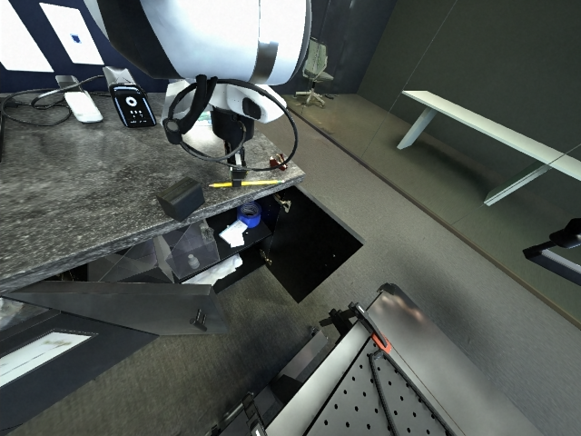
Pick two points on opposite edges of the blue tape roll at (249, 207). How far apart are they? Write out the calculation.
True span ≈ 10.3 cm
Opposite edges: (237, 214), (260, 214)
Span in the image = 260 - 237 = 23 px
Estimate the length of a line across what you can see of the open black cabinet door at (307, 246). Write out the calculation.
True span ≈ 30.5 cm
Opposite edges: (279, 214), (332, 273)
Span in the image = √((332 - 279)² + (273 - 214)²) = 79 px
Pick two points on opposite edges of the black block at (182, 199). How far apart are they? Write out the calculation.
True span ≈ 6.6 cm
Opposite edges: (173, 184), (191, 213)
Span in the image = √((191 - 173)² + (213 - 184)²) = 34 px
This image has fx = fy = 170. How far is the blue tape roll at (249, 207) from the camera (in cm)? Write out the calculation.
Distance from the camera = focal length × true span / span in the image = 170 × 10.3 / 23 = 76.1 cm
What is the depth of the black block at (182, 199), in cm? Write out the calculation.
Distance from the camera = focal length × true span / span in the image = 170 × 6.6 / 34 = 33.0 cm
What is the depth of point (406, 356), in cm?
35.8
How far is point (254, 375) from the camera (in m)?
0.86
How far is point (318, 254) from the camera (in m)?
0.64
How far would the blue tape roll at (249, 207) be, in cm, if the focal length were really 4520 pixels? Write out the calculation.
Distance from the camera = focal length × true span / span in the image = 4520 × 10.3 / 23 = 2024.2 cm
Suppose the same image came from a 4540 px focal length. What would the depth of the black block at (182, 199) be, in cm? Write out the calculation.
Distance from the camera = focal length × true span / span in the image = 4540 × 6.6 / 34 = 881.3 cm
